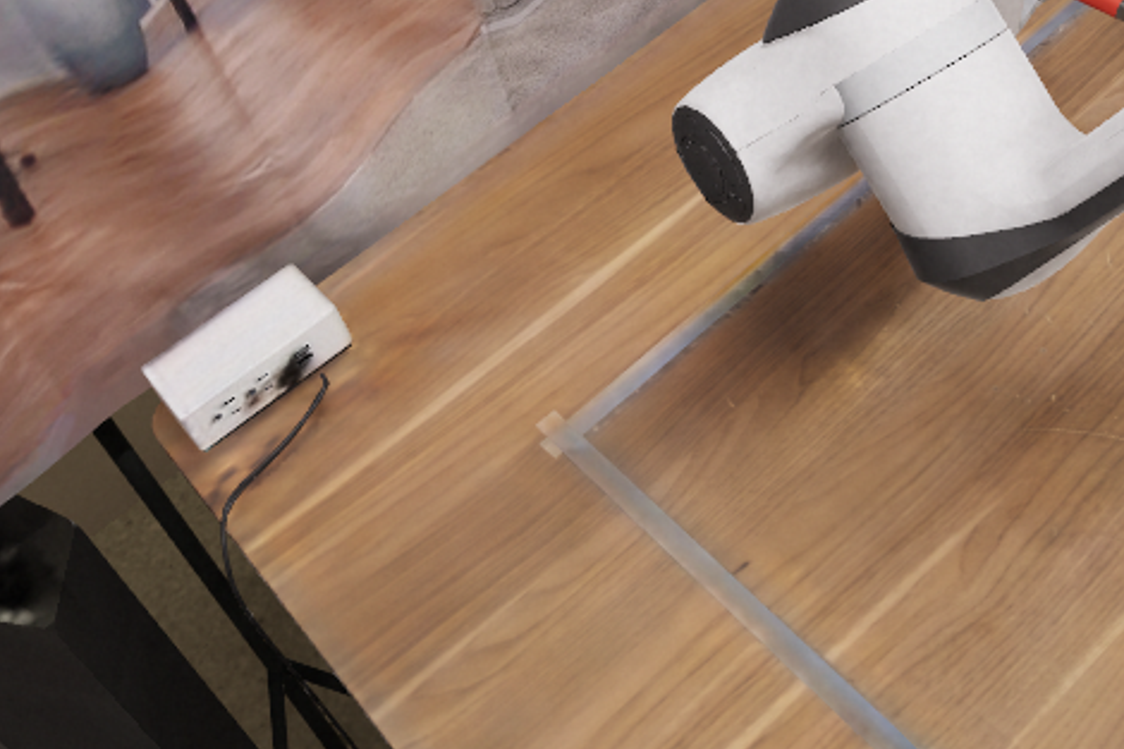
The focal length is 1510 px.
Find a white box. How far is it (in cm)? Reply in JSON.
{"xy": [235, 381], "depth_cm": 111.1}
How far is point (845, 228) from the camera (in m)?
1.15
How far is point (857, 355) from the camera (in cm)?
106.2
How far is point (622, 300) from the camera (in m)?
1.15
